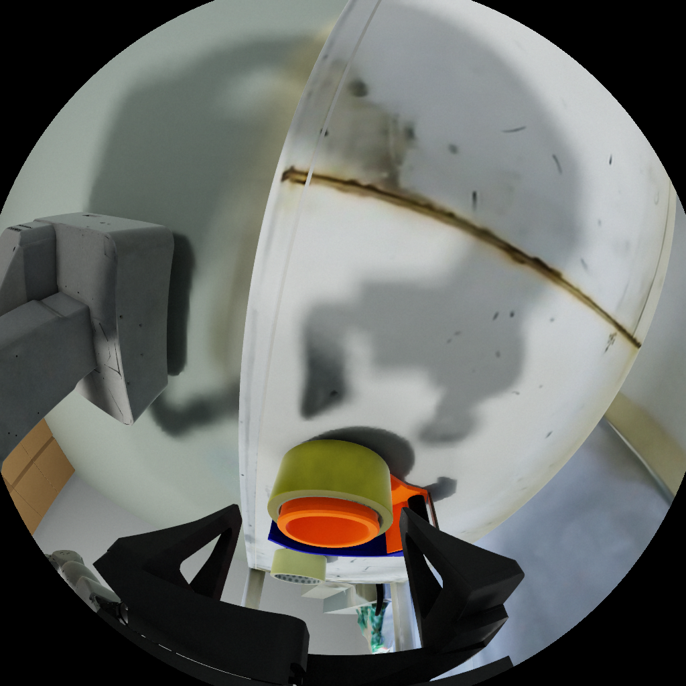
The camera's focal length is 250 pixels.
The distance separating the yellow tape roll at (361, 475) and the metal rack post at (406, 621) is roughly 61.6 cm.
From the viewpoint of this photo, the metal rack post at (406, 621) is 32.0 cm away.
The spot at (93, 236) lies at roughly 28.1 cm from the camera.
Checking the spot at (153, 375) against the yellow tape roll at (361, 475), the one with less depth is the yellow tape roll at (361, 475).
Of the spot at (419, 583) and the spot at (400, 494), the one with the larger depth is the spot at (400, 494).
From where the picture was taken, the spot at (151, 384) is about 54.4 cm away.
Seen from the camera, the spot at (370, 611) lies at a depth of 68.2 cm.
